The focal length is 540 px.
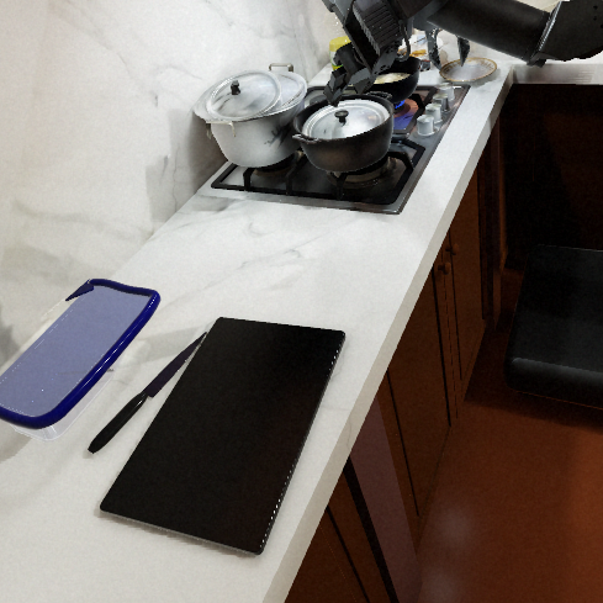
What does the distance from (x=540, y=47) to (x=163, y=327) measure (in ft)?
2.443

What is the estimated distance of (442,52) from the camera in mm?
1562

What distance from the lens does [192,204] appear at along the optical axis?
48.86 inches

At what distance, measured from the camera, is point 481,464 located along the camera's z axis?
1.588 m

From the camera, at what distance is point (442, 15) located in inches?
30.43

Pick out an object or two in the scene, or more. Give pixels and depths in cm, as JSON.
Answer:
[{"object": "small metal lid", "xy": [249, 96], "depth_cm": 111.2}, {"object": "dark cutting board", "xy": [228, 498], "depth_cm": 69.3}, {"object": "kitchen knife", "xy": [122, 413], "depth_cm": 82.9}, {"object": "blue-rimmed container", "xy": [21, 396], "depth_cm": 81.7}, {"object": "steel gas hob", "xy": [207, 191], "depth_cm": 125.5}]

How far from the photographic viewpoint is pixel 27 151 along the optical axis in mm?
914

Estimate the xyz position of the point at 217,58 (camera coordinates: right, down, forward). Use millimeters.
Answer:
(-198, -577, 1254)

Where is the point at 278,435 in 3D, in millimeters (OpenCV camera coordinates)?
(-29, 174, 738)

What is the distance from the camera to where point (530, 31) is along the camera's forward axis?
0.741 m

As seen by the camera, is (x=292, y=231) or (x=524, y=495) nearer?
(x=292, y=231)

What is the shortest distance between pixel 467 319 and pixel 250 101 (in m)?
0.877

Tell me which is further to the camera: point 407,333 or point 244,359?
point 407,333

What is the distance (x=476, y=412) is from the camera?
1.705m

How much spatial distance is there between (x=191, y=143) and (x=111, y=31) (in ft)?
0.959

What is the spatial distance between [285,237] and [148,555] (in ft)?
1.933

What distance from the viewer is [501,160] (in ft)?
5.449

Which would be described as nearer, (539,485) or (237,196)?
(237,196)
